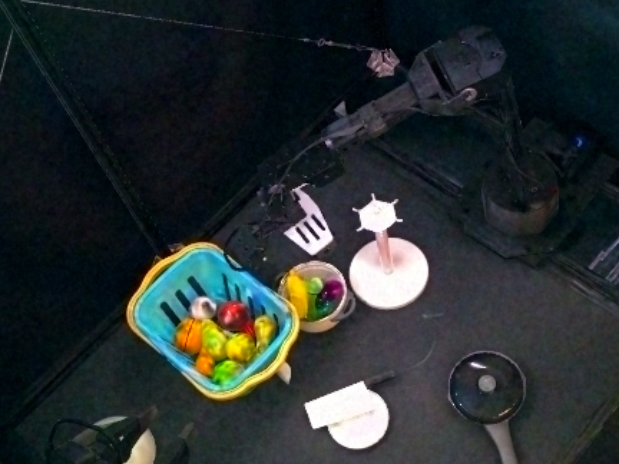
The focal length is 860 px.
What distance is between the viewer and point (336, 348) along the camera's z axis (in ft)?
4.753

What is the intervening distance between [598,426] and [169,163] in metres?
0.805

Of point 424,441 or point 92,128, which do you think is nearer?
point 92,128

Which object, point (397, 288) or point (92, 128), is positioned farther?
point (397, 288)

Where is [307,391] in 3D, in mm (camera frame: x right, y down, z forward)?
(-3, 262, 1418)

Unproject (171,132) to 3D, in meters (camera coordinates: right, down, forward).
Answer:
(-0.224, -0.162, 1.404)

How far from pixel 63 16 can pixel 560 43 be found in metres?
0.798

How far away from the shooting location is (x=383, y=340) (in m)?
1.442

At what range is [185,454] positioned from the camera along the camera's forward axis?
105.8 centimetres

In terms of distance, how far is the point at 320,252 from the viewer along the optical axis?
130.2 centimetres

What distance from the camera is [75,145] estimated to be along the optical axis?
4.148 feet

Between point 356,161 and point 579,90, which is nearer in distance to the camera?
point 579,90

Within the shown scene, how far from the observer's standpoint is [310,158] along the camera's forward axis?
3.921 ft

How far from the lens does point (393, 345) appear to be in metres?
1.433

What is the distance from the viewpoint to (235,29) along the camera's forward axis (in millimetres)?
1385

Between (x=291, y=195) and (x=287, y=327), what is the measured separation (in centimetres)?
21.4

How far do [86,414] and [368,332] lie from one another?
491 mm
